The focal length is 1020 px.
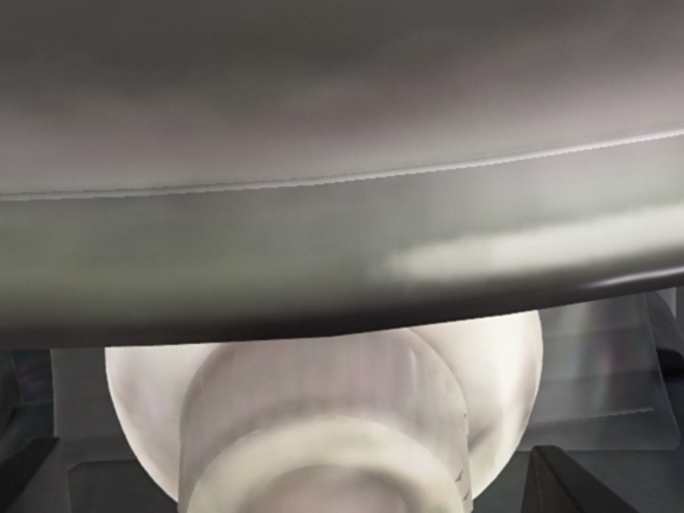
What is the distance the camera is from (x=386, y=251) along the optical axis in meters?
0.043

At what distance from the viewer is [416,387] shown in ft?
0.348

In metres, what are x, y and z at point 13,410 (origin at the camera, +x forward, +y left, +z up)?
(0.273, 0.088, -0.042)

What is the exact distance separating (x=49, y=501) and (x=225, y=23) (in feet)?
0.233

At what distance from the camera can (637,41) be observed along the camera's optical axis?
45 millimetres

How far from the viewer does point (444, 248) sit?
0.043m

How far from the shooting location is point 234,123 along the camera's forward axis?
4.5 centimetres

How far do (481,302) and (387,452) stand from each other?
0.058 meters

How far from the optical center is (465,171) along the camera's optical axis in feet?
0.140

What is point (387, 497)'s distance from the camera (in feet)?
0.325

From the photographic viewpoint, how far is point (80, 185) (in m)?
0.043

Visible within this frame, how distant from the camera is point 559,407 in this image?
0.725ft

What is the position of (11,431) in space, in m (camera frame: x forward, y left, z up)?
(0.265, 0.086, -0.046)

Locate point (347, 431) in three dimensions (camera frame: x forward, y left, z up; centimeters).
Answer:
(9.8, -0.1, -1.7)

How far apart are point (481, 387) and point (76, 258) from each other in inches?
3.29
